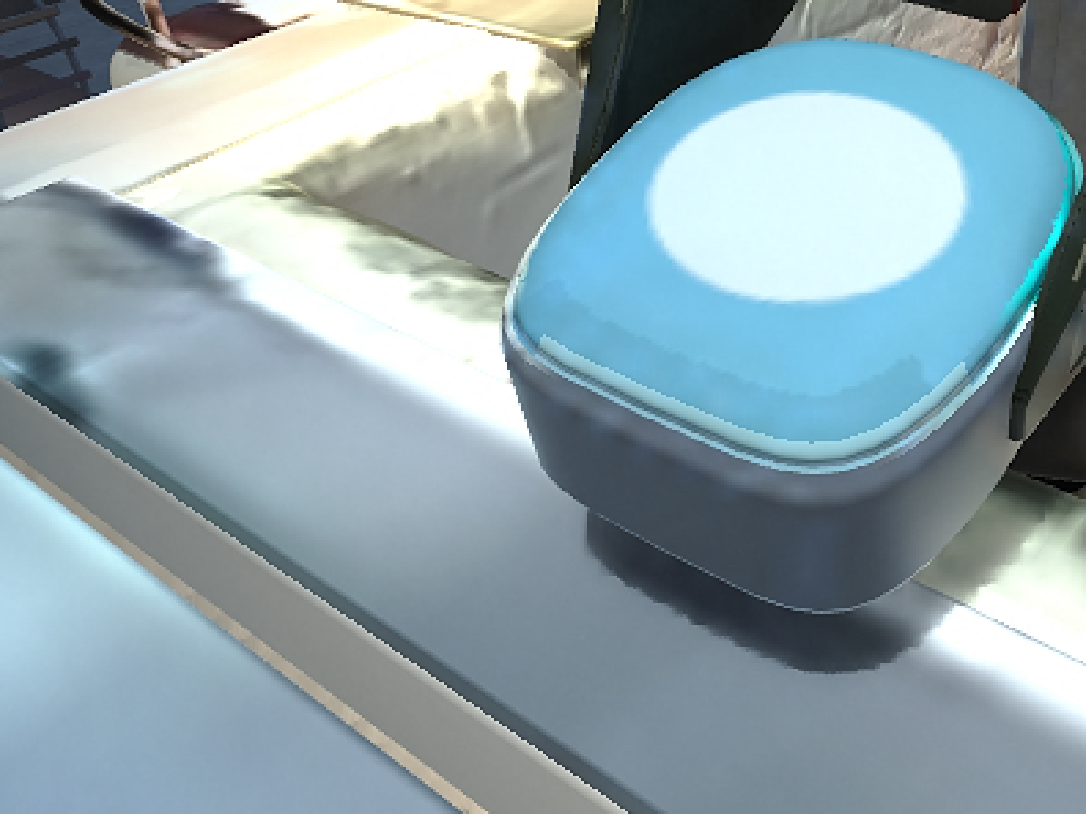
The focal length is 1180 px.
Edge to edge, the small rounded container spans 6.7 cm.
